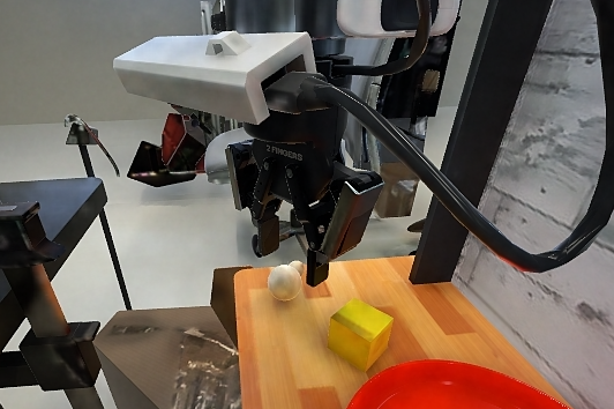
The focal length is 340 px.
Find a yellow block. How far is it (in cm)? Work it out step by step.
Position in the image: (353, 321)
Endpoints: (341, 357), (374, 308)
Size in pixels = √((374 − 341)² + (357 − 308)²) = 59 px
Physical size ≈ 5.1 cm
Depth = focal length × physical size / size in pixels = 340 × 5.1 / 59 = 29.4 cm
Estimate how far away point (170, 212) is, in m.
1.84
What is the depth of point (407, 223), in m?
1.67
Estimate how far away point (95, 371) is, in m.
0.21
